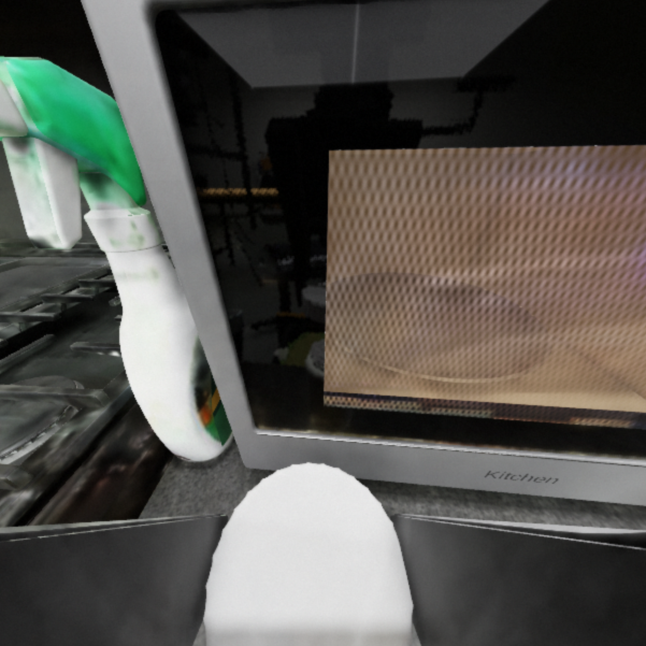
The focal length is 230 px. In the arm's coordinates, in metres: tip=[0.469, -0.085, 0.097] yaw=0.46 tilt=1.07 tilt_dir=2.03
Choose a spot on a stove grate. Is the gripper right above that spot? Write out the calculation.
Stove grate: at (20, 486)
Where the gripper would land: (309, 567)
Gap right in the picture: about -0.172 m
Gap up in the picture: about 0.038 m
Picture right, in the arm's axes = (cos(yaw), sin(yaw)) = (cos(0.46), sin(0.46)) = (0.896, 0.444)
Picture up, in the arm's axes = (-sin(yaw), cos(yaw)) = (-0.444, 0.896)
Move = gap right * picture right + gap up * picture up = -0.172 * (0.896, 0.444) + 0.038 * (-0.444, 0.896) = (-0.171, -0.042) m
Target = tip + move = (0.469, -0.085) + (-0.171, -0.042) = (0.298, -0.127) m
Length of the move = sqrt((-0.171)^2 + (-0.042)^2) = 0.176 m
Lined up (within 0.02 m)? 0.176 >= 0.02, so no
